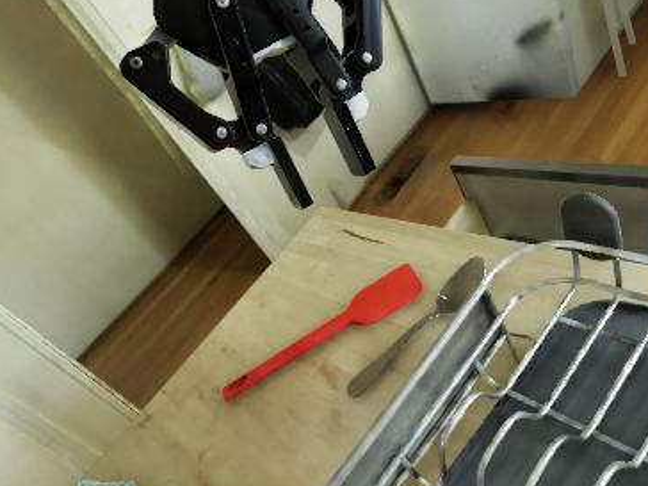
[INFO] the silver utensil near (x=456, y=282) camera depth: 551 mm
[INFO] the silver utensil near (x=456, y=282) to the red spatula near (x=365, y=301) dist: 103 mm
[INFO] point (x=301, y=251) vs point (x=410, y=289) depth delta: 161 mm
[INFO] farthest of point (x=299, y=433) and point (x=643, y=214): point (x=643, y=214)
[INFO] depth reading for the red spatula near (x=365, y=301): 596 mm
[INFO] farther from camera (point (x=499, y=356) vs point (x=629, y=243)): point (x=629, y=243)
